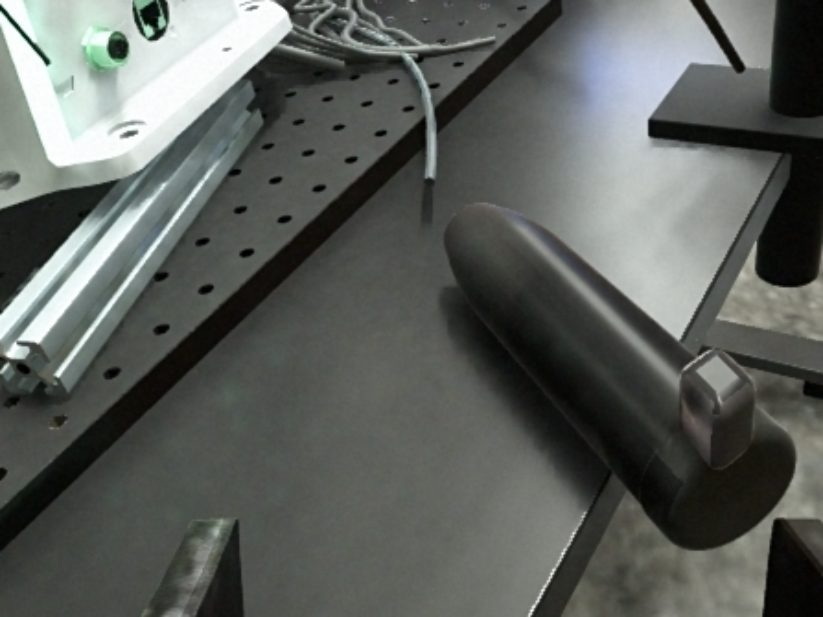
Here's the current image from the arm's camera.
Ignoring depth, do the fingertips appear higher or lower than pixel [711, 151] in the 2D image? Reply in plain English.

The fingertips are lower in the 2D image.

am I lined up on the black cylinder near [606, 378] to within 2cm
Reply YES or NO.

NO

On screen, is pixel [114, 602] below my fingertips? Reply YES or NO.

YES.

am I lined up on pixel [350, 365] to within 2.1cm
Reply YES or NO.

NO

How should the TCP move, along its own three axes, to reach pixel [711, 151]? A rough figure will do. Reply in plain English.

Move 12cm to the right, 4cm up and 26cm forward.

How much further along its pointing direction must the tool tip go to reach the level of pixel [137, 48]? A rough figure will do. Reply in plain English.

Approx. 26cm.

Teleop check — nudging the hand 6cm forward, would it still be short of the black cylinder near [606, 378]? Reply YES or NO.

YES

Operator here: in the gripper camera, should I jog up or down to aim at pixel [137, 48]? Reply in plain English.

Up, in the camera frame.

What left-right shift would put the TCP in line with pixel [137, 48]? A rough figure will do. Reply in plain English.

Best guess: 13cm to the left.

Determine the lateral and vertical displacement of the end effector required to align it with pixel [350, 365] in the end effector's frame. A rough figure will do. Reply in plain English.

To center pixel [350, 365] on the tool axis, the gripper moves 4cm to the left and 3cm down.

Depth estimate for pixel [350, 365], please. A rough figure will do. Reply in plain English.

The camera is 32cm from pixel [350, 365].

